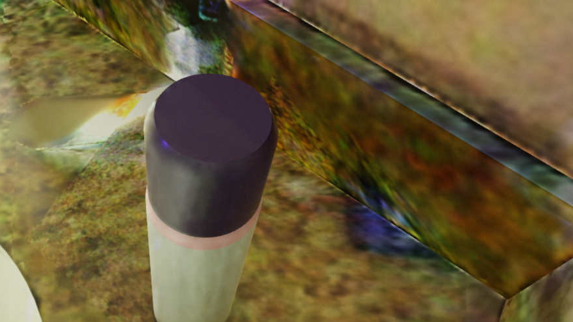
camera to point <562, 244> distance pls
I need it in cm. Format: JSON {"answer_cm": 26.1}
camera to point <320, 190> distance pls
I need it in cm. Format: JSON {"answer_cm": 33.9}
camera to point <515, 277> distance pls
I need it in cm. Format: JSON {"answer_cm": 29.9}
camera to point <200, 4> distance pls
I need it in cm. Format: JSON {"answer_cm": 30.2}
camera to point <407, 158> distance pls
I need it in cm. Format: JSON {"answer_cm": 28.6}
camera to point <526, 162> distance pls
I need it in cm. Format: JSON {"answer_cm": 25.3}
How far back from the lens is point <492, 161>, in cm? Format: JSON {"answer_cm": 25.2}
